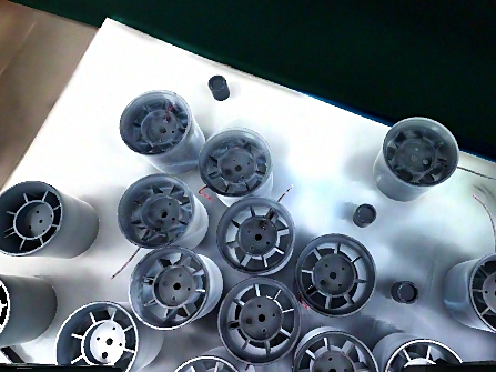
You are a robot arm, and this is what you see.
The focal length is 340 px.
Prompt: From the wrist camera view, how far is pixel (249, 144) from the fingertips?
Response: 0.207 m

